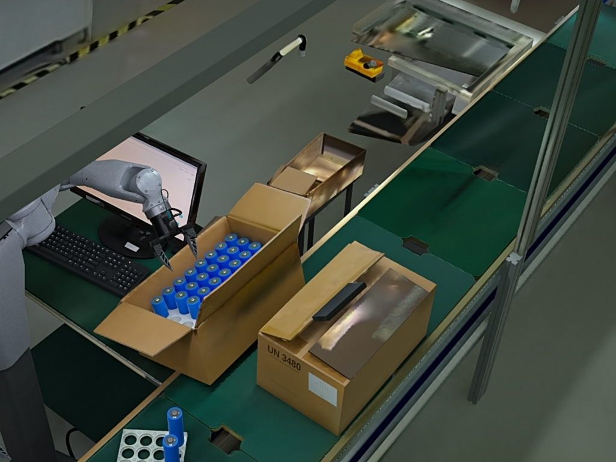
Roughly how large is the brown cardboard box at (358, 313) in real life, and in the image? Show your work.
Actual size ≈ 53.1 cm
Edges: (283, 401), (400, 265)
Apparent size = √((400 - 283)² + (401 - 265)²) = 179 px
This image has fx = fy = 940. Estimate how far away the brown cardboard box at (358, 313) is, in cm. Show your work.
Distance from the camera = focal length · actual size / apparent size = 940 · 53.1 / 179 = 278.8 cm
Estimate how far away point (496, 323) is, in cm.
337.9
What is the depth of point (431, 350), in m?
2.985
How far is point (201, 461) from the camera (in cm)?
254.7
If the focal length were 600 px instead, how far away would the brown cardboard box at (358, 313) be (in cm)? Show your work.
Distance from the camera = focal length · actual size / apparent size = 600 · 53.1 / 179 = 178.0 cm
